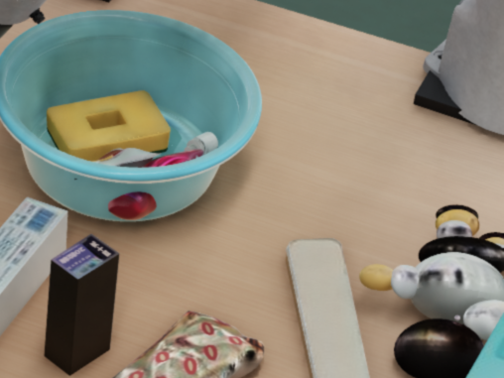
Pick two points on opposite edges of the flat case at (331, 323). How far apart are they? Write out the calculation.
Physical size ≈ 4.9 cm
Endpoints: (299, 331), (357, 318)
Apparent size = √((357 − 299)² + (331 − 318)²) = 59 px
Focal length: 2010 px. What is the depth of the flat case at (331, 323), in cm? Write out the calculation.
Depth = focal length × physical size / apparent size = 2010 × 4.9 / 59 = 166.9 cm
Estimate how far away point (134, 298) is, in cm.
170.9
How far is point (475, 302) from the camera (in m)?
1.670
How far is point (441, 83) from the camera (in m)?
1.968
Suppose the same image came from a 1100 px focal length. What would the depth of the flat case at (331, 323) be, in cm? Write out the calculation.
Depth = focal length × physical size / apparent size = 1100 × 4.9 / 59 = 91.4 cm
